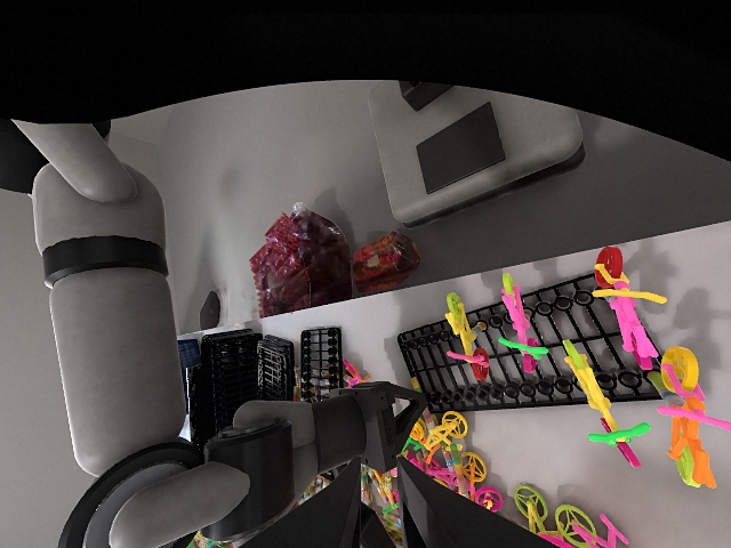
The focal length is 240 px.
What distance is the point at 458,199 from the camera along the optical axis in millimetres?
653

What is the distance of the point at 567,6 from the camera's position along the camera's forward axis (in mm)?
22

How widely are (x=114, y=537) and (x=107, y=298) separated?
0.413 ft

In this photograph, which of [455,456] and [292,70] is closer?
[292,70]

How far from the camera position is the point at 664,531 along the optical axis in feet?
0.625

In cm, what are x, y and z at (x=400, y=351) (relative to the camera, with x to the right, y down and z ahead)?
(4.9, 10.9, 33.4)

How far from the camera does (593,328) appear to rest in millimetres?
211

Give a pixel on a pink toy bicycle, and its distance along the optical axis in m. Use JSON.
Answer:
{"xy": [616, 301], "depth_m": 0.156}

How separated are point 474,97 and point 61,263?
0.772 metres

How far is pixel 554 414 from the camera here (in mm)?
231

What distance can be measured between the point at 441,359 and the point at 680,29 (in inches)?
12.41

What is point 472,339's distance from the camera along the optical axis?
0.697ft

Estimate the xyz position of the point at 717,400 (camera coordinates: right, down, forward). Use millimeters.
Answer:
(256, 92, 172)

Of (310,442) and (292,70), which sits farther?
(310,442)

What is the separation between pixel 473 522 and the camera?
4.6 cm

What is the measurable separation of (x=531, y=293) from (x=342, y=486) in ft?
0.790

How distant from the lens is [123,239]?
169 millimetres

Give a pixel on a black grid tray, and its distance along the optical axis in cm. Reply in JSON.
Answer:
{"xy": [618, 377], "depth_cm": 19.5}

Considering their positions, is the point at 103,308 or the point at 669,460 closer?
the point at 103,308
